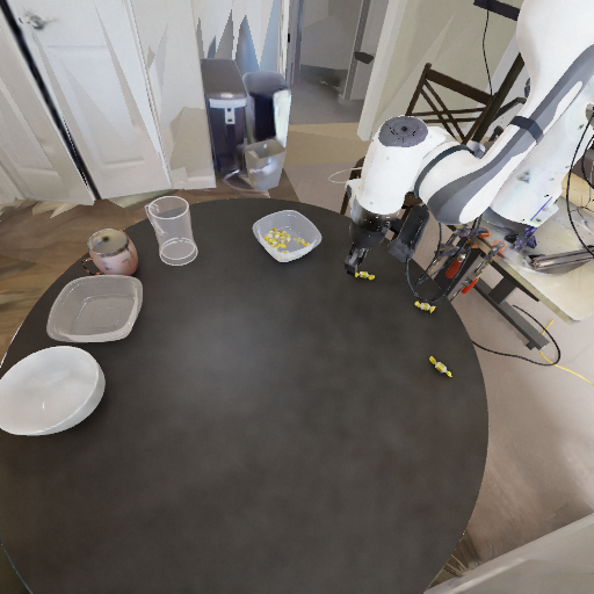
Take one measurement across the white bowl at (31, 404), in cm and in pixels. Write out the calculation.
Actual span: about 16.0 cm
Edge pixels: (52, 347), (52, 433)
Apparent span = 433 - 347 = 86 px
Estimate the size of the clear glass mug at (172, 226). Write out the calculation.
Actual span: about 17.5 cm
Edge pixels: (163, 197), (185, 264)
Apparent span = sqrt((185 - 163)^2 + (264 - 197)^2) = 71 px
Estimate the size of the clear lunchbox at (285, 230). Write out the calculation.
Actual span: about 15.9 cm
Edge pixels: (273, 213), (302, 256)
Apparent span = sqrt((302 - 273)^2 + (256 - 213)^2) = 52 px
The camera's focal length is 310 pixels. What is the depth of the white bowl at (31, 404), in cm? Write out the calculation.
Depth = focal length * actual span / apparent span = 310 * 16.0 / 86 = 57.7 cm
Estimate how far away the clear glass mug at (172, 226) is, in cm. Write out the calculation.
Depth = focal length * actual span / apparent span = 310 * 17.5 / 71 = 76.4 cm
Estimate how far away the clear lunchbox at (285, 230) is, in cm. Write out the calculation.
Depth = focal length * actual span / apparent span = 310 * 15.9 / 52 = 94.8 cm
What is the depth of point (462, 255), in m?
0.946
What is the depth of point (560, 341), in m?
1.735
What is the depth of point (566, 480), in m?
1.296
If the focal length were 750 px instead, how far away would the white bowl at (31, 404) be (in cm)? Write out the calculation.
Depth = focal length * actual span / apparent span = 750 * 16.0 / 86 = 139.5 cm
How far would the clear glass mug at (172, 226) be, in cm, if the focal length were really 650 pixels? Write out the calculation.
Depth = focal length * actual span / apparent span = 650 * 17.5 / 71 = 160.2 cm
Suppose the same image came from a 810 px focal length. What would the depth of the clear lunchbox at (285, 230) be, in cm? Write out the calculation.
Depth = focal length * actual span / apparent span = 810 * 15.9 / 52 = 247.7 cm
